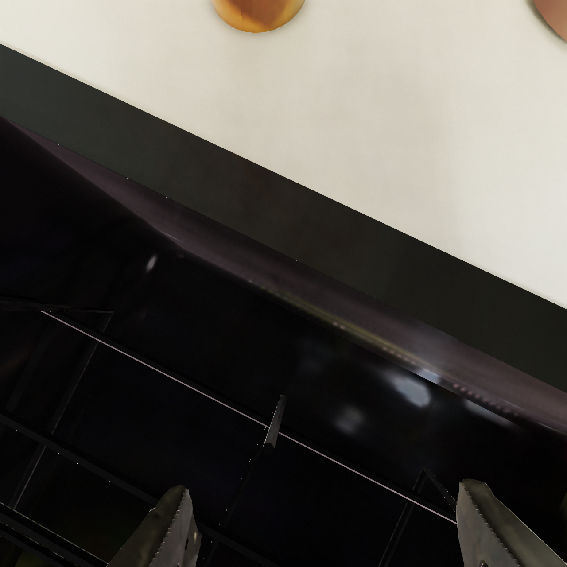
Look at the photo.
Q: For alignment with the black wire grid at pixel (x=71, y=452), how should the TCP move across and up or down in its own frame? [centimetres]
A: left by 7.3 centimetres and down by 1.2 centimetres
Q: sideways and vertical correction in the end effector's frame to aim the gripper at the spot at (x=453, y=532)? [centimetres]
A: right by 10.4 centimetres and down by 18.7 centimetres
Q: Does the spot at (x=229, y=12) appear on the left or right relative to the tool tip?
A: left
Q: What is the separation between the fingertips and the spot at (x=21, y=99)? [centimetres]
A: 14.7 centimetres
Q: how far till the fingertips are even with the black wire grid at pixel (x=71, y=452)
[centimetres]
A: 2.3 centimetres
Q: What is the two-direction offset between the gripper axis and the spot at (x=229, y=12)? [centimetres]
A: left by 2.7 centimetres and up by 10.7 centimetres
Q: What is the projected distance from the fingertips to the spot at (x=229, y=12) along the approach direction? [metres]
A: 0.082 metres
